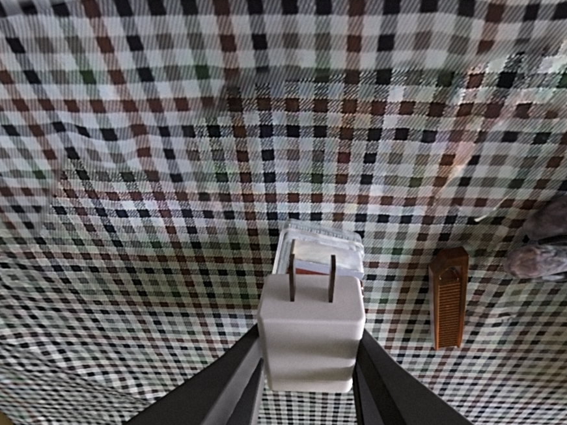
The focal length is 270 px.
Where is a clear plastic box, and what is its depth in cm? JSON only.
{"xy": [332, 238], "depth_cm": 16.4}
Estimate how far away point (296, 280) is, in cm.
9.8
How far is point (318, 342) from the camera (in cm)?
9.0
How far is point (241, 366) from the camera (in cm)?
7.2
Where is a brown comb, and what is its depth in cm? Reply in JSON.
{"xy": [446, 298], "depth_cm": 19.6}
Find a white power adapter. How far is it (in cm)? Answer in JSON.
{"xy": [299, 347], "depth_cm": 9.1}
